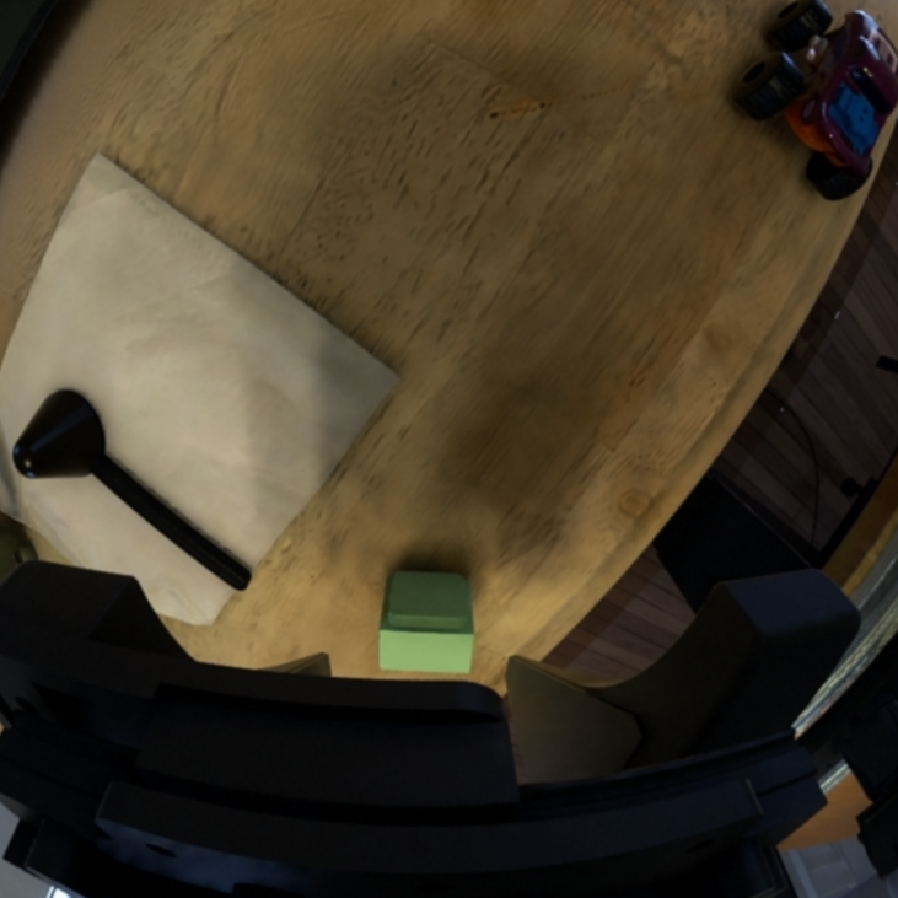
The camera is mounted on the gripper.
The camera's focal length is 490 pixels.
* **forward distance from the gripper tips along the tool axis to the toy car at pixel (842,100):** 0.5 cm
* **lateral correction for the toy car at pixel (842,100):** 12.1 cm to the right
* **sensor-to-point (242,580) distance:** 17.5 cm
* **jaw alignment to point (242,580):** 6.8 cm to the left / 0.6 cm up
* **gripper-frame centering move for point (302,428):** 3.9 cm to the left / 6.5 cm up
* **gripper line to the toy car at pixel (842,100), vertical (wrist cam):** 18.4 cm up
